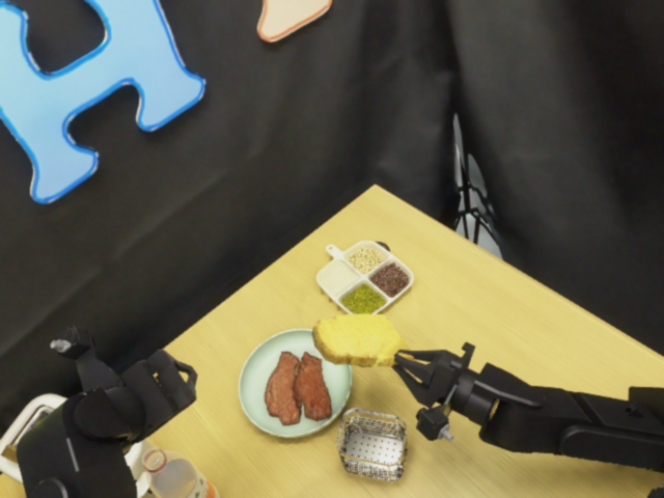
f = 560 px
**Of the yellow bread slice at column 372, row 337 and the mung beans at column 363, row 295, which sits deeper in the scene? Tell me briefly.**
Looks like the mung beans.

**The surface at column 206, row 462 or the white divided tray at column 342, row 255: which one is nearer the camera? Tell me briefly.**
The surface at column 206, row 462.

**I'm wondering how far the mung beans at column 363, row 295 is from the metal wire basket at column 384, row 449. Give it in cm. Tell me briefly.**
Around 30.9 cm, point to point.

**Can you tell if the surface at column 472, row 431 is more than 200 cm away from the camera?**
no

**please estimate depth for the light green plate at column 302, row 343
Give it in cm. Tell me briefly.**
Depth: 106.5 cm.

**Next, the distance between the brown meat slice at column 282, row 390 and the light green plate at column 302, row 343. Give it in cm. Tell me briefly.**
roughly 10.2 cm

